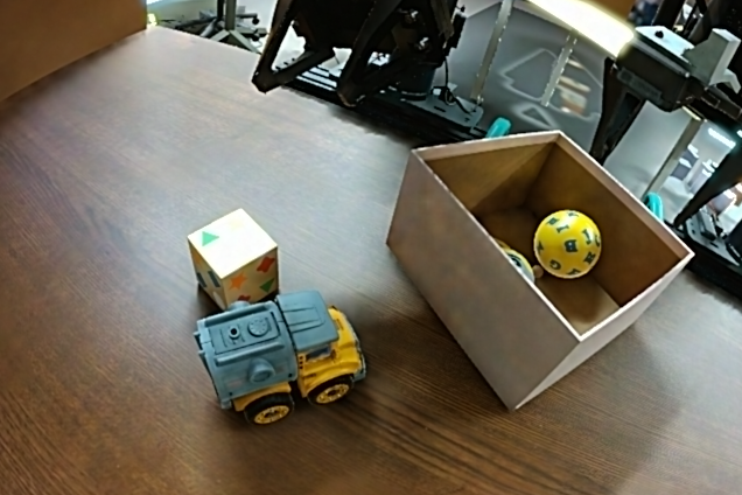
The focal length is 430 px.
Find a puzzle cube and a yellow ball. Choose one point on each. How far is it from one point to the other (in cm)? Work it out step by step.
Puzzle cube: pixel (243, 276), depth ~ 27.4 cm
Yellow ball: pixel (571, 234), depth ~ 36.9 cm
Difference across the image ~ 25.7 cm
Depth difference = 36.9 - 27.4 = 9.5 cm
Straight-line distance = sqrt(difference across the image**2 + depth difference**2) = sqrt(25.7**2 + 9.5**2) = 27.4 cm
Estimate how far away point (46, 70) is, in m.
0.436
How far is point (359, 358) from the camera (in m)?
0.273
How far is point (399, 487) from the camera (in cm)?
24.2
